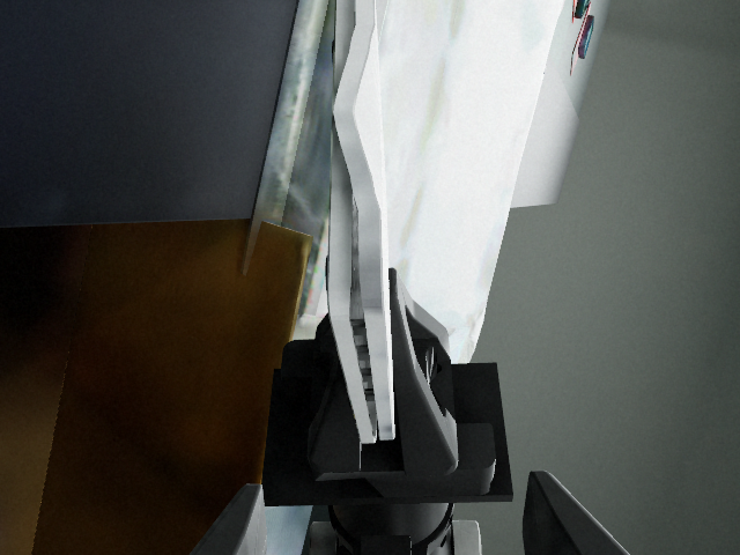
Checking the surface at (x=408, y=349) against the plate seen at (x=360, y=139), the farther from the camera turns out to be the surface at (x=408, y=349).
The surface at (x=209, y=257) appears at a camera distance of 522 mm.
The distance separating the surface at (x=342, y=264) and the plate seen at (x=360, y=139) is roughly 32 mm.
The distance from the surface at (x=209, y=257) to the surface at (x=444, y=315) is 184 mm.
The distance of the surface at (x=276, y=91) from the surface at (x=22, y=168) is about 214 mm.
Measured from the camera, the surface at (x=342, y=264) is 175 mm away.
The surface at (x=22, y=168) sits 296 mm from the camera.
